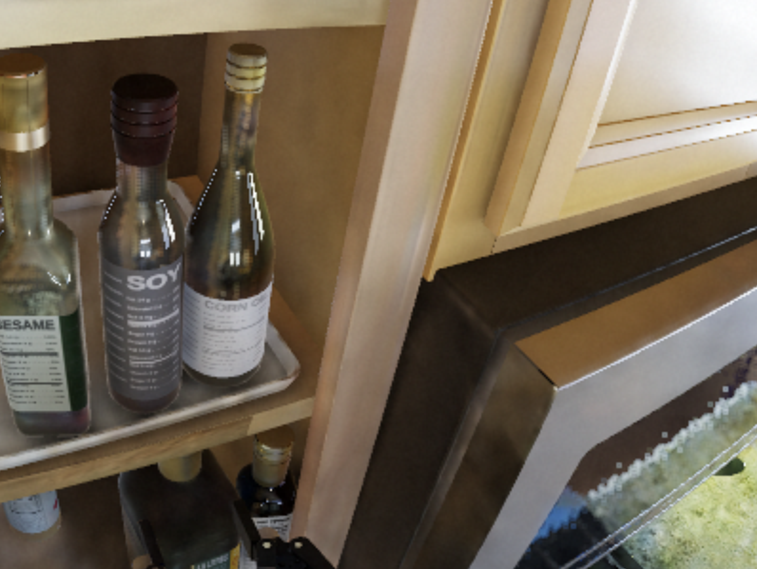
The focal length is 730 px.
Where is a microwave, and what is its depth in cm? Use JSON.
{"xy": [565, 404], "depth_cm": 33.8}
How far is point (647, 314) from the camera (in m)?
0.384
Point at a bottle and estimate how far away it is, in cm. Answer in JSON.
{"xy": [227, 202], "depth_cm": 36.6}
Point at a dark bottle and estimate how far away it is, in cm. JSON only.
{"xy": [155, 273], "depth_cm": 34.0}
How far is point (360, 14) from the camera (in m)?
0.310
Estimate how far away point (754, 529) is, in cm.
130.7
